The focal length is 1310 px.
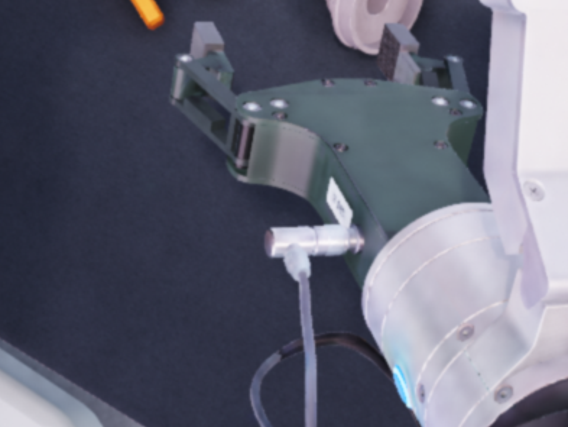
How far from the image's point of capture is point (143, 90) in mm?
687

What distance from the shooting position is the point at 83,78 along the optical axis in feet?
2.257

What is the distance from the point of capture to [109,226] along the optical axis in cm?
68.1

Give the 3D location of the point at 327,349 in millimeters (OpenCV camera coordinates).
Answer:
(22, 69, 673)

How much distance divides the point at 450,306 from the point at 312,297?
0.330 metres

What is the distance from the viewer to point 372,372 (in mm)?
672

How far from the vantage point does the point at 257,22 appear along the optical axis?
689 millimetres

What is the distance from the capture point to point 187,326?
0.675 meters

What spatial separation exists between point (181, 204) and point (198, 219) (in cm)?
1.2

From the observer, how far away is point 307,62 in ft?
2.253

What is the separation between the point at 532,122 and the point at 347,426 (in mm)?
373

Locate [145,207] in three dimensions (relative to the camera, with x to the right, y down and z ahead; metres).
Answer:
(-0.072, -0.003, 0.681)

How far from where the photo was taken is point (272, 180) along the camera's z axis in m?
0.441

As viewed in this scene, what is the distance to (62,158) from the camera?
68.4 centimetres

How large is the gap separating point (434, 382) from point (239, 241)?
0.344 metres

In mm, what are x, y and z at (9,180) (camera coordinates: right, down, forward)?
(-144, -17, 684)

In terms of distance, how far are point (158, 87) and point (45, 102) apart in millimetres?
60

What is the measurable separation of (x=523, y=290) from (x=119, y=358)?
0.384m
